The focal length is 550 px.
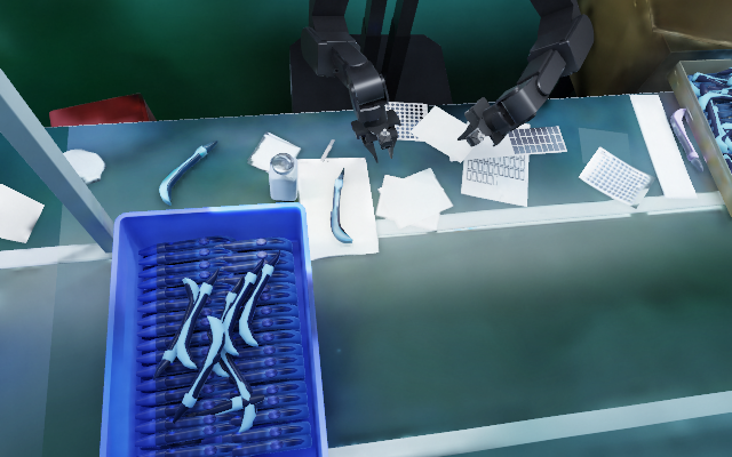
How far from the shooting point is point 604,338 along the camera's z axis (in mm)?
1231

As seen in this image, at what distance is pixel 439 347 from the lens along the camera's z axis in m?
1.181

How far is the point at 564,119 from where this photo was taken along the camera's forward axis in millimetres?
1476

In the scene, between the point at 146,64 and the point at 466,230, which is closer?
the point at 466,230

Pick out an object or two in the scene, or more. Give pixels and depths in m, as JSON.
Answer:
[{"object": "long white strip", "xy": [661, 143], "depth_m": 1.476}, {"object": "open box", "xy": [683, 95], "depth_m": 1.523}, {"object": "sticker sheet", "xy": [625, 190], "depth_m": 1.385}]

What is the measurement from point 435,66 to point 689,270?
122.0cm

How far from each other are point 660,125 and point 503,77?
1097 mm

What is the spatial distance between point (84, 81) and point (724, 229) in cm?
231.8

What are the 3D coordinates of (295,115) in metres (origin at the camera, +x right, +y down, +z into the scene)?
(-0.178, -0.285, 1.386)

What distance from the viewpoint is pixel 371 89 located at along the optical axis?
113.3cm

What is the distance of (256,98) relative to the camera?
2306mm

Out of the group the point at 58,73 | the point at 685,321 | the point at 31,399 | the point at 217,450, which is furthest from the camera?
the point at 58,73

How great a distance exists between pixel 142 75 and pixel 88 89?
0.216 meters

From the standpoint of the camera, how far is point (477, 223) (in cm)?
131.3

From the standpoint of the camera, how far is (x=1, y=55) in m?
2.256

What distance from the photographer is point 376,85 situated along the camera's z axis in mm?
1132

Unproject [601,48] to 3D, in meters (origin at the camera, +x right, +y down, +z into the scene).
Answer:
(0.778, -0.596, 1.812)

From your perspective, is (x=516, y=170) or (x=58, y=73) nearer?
(x=516, y=170)
